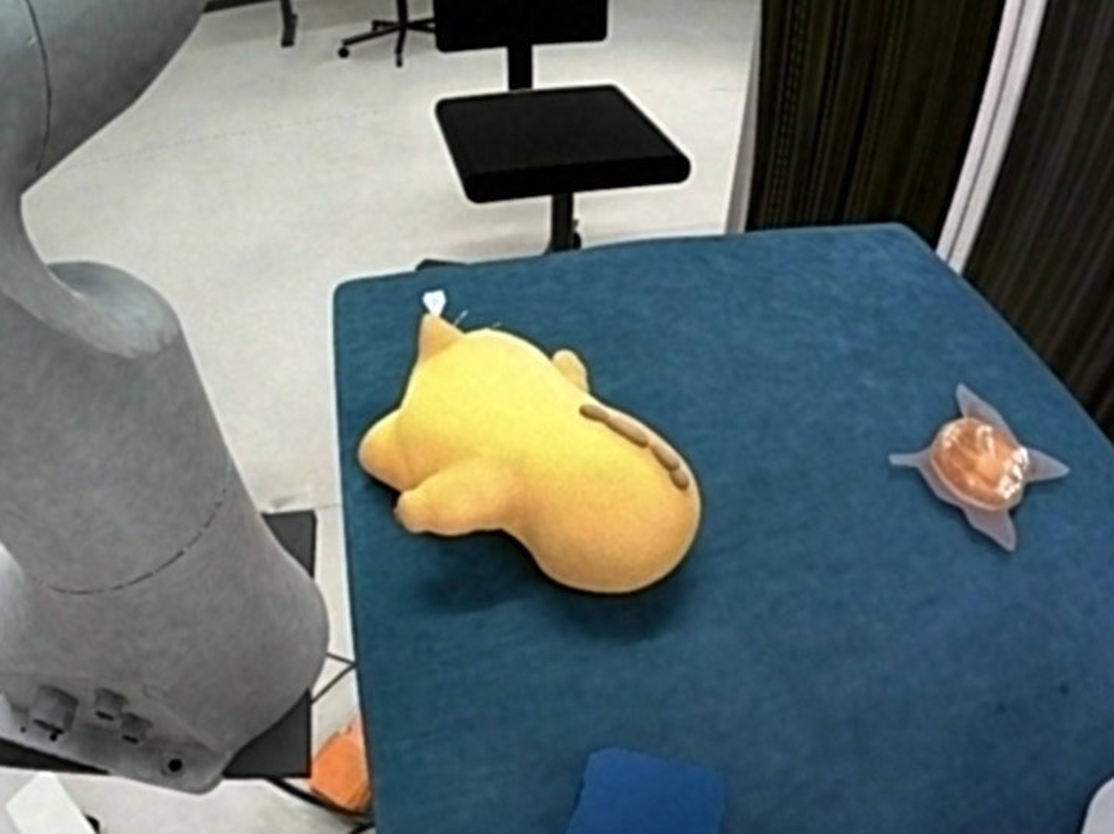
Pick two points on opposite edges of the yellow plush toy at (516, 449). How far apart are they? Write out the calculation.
True span ≈ 17.2 cm
Edges: (403, 401), (696, 527)
Span in the image = √((696 − 403)² + (527 − 401)²) = 319 px
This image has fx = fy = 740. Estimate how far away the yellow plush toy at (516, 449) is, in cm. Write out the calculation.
Distance = focal length × true span / span in the image = 740 × 17.2 / 319 = 39.9 cm
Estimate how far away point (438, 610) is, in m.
0.406
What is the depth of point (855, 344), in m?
0.556
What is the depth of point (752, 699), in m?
0.353
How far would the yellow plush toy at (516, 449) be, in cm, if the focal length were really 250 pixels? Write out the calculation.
Distance = focal length × true span / span in the image = 250 × 17.2 / 319 = 13.5 cm
